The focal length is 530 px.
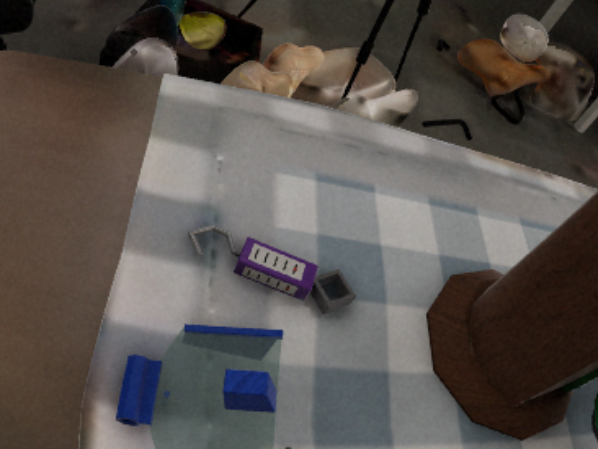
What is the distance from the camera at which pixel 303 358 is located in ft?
1.12

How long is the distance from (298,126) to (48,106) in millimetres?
217

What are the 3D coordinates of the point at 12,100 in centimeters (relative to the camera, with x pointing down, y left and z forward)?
(-10.0, 23.5, 38.4)

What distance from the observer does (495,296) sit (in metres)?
0.35

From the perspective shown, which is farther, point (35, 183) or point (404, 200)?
point (404, 200)

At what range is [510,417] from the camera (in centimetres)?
34.5

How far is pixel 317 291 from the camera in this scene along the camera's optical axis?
14.14 inches

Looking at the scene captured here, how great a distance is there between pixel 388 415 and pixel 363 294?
9.2cm

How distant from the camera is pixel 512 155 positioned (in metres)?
1.91

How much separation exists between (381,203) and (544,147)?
6.178ft

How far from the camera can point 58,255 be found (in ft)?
1.07

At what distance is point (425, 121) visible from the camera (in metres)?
1.80

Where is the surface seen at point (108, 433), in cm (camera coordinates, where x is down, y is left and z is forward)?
(11.6, 11.1, 27.3)

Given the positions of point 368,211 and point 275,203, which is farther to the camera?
point 368,211

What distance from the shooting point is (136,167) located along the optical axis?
38.7 centimetres

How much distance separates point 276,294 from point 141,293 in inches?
3.64

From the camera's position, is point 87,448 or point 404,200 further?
point 404,200
